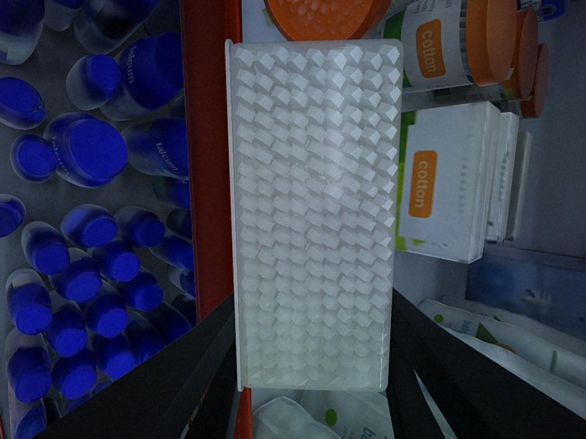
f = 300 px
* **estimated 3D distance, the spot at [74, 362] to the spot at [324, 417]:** 27.7 cm
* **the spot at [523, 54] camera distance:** 22.9 cm
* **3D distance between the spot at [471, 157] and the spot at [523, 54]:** 10.9 cm
